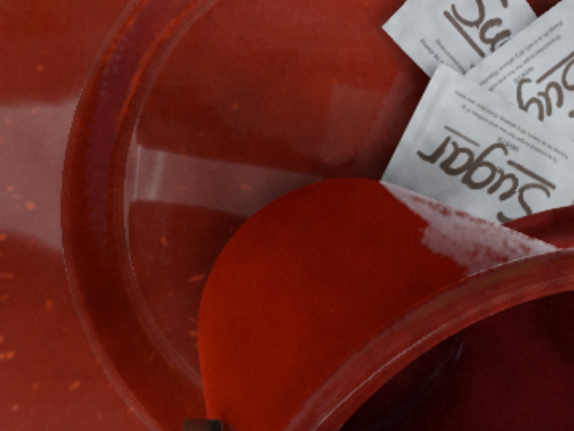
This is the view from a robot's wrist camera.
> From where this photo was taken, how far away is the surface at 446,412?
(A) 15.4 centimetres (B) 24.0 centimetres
A
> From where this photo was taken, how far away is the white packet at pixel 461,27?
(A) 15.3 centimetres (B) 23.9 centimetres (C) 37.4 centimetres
A
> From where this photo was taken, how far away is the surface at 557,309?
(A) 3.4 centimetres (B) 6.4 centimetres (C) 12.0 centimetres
C
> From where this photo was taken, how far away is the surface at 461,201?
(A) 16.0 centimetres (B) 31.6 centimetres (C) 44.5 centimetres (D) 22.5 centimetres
A
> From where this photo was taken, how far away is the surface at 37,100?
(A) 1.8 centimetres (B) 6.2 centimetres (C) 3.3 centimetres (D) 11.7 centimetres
D
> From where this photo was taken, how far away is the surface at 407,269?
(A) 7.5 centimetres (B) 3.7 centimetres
A
